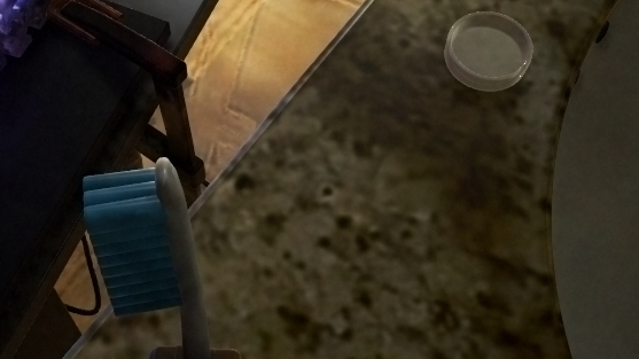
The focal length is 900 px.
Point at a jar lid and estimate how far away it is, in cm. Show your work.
Location: (495, 43)
Opposite edges: (446, 41), (529, 61)
Size in the image = √((529 - 446)² + (61 - 41)²) = 85 px
Real size ≈ 3.6 cm
Distance = focal length × real size / size in the image = 900 × 3.6 / 85 = 38.1 cm
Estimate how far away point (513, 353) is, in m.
0.331
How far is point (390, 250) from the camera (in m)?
0.352
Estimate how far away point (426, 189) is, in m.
0.365
